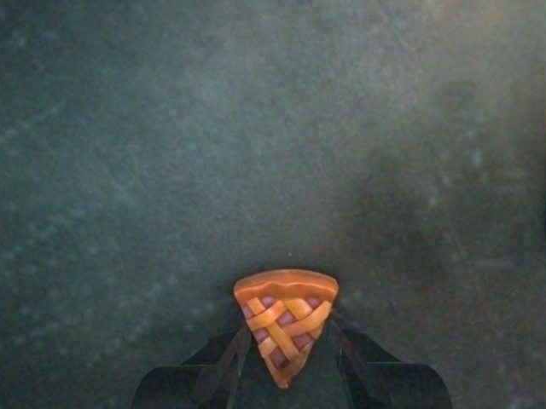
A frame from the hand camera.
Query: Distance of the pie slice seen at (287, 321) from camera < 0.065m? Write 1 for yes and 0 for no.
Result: 0
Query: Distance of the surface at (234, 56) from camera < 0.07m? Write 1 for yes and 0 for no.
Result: 0
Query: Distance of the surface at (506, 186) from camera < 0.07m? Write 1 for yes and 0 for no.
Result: 0
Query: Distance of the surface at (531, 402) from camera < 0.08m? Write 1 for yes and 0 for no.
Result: 0
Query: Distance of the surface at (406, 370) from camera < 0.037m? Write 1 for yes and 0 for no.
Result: 0
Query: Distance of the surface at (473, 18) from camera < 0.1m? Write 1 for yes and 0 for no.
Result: 0
